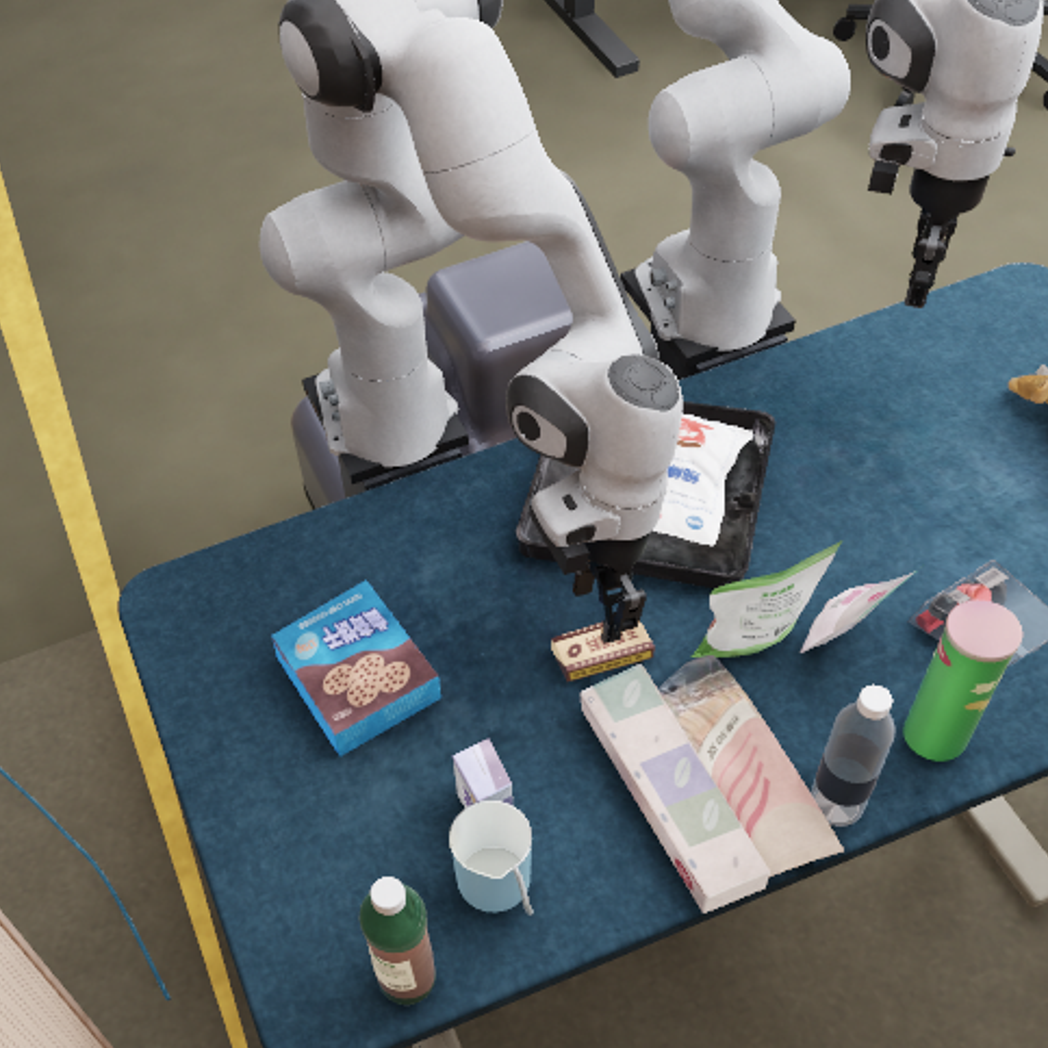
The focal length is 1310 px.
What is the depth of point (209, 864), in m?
1.453
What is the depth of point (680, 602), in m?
1.604
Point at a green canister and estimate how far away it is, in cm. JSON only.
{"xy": [940, 734], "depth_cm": 140.8}
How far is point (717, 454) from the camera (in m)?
1.679
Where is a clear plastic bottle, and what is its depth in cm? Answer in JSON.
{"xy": [868, 747], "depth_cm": 127.9}
